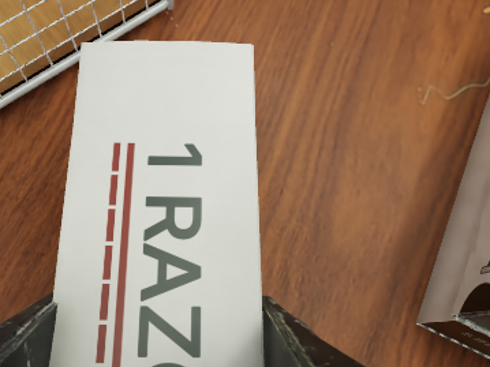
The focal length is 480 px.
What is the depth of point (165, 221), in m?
0.135
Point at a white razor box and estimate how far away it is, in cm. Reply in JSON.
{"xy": [180, 152], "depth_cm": 14.3}
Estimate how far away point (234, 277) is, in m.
0.130
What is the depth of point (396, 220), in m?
0.241
